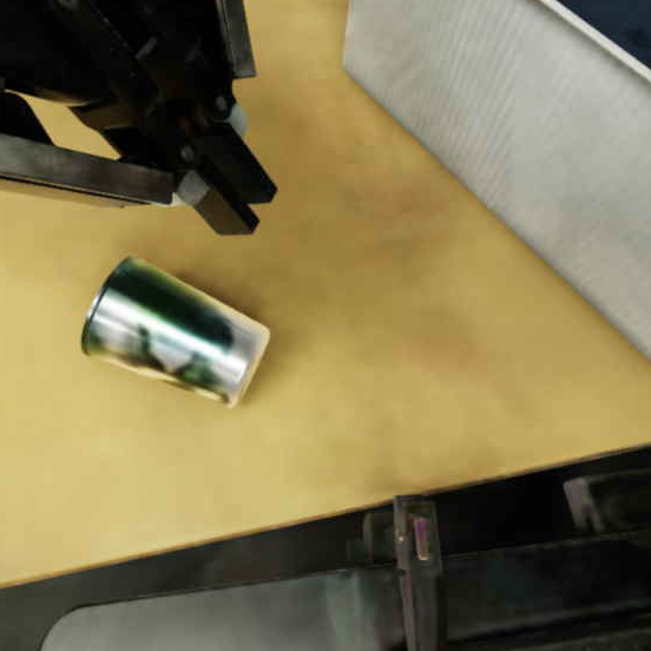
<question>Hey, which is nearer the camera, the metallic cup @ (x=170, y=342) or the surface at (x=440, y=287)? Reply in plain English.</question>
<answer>The metallic cup @ (x=170, y=342), by the look of it.</answer>
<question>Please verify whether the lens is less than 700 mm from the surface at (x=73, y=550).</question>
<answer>Yes</answer>
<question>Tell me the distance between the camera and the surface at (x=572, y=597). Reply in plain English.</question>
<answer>317 mm, roughly.</answer>
